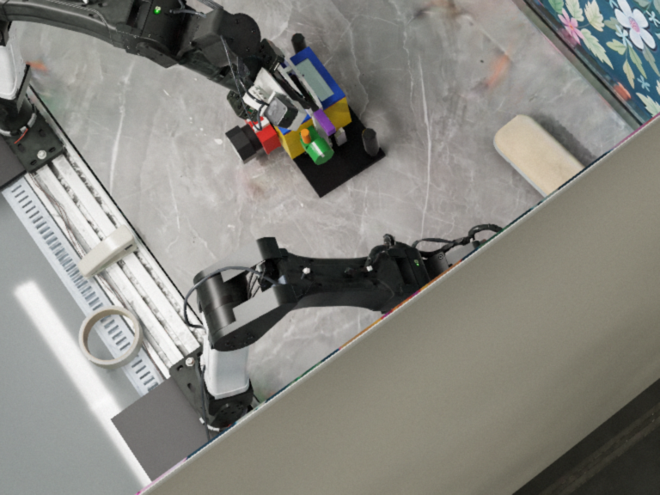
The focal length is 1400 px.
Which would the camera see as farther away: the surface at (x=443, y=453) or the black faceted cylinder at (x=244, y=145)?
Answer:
black faceted cylinder at (x=244, y=145)
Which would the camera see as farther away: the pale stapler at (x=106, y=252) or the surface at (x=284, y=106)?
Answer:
pale stapler at (x=106, y=252)
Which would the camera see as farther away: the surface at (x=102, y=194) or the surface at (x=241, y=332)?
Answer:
surface at (x=102, y=194)
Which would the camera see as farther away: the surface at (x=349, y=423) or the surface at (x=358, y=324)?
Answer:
surface at (x=358, y=324)
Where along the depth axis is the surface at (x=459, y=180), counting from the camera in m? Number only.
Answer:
2.15
